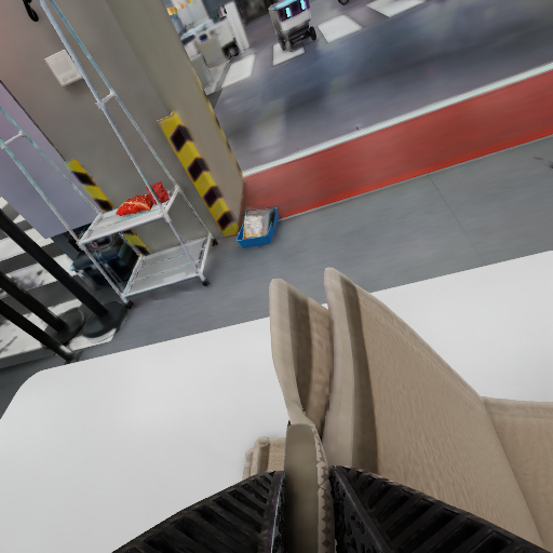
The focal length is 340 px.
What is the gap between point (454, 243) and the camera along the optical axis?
1.53 metres

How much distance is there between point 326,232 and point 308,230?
12.6cm

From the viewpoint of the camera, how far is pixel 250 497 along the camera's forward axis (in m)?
0.06

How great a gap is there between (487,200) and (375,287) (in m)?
0.73

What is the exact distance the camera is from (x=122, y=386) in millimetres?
507

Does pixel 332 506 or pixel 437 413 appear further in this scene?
pixel 437 413

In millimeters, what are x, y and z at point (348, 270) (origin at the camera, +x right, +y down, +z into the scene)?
(348, -29, 1650)

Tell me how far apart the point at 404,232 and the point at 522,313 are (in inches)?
55.08

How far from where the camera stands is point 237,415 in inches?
16.04

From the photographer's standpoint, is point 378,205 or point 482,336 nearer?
point 482,336

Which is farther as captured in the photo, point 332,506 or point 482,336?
point 482,336

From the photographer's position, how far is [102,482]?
1.339ft

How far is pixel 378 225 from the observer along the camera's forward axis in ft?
5.93

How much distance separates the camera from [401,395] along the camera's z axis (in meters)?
0.14

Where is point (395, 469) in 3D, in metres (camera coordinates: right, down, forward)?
(0.040, 0.064, 0.113)

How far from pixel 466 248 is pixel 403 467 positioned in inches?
62.58

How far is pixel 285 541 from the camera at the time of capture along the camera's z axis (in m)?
0.07
